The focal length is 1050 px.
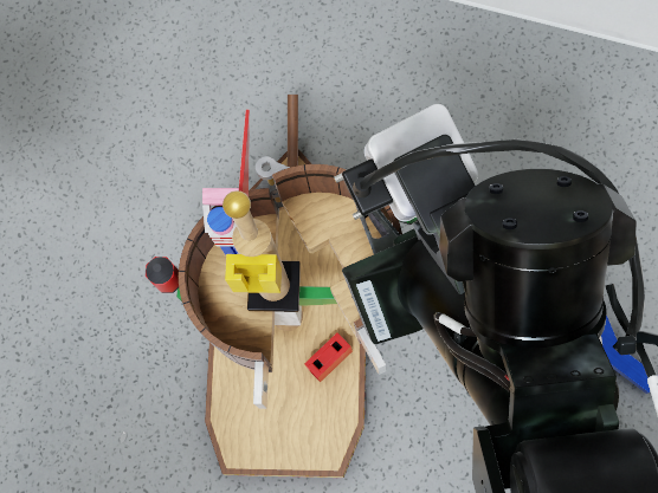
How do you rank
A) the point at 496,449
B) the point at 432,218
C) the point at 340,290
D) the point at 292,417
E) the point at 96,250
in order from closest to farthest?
the point at 496,449
the point at 432,218
the point at 340,290
the point at 292,417
the point at 96,250

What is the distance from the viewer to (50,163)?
2.699ft

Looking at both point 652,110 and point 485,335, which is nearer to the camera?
point 485,335

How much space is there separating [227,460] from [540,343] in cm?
35.3

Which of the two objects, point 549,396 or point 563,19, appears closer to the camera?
point 549,396

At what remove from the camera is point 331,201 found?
655 millimetres

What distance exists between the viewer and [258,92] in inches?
32.65

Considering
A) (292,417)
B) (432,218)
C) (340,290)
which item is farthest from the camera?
(292,417)

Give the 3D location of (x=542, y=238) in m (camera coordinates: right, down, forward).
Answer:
(0.083, -0.003, 0.411)

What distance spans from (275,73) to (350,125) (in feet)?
0.244

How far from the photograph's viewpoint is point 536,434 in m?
0.439

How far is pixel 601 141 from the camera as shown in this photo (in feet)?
2.645

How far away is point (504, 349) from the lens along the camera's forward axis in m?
0.441

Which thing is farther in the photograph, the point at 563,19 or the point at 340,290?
the point at 563,19

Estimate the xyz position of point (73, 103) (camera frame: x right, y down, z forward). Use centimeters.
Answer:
(-20.1, -11.3, 83.4)

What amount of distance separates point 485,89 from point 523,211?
411 millimetres

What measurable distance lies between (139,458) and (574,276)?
43.9 cm

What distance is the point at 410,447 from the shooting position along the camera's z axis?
2.478ft

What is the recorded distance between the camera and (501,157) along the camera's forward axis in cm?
80.7

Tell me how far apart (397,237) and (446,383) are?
9.38 inches

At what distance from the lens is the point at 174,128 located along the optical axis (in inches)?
32.49

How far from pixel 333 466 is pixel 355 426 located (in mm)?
32

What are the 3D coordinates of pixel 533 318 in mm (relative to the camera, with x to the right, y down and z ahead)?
(84, 30, 431)
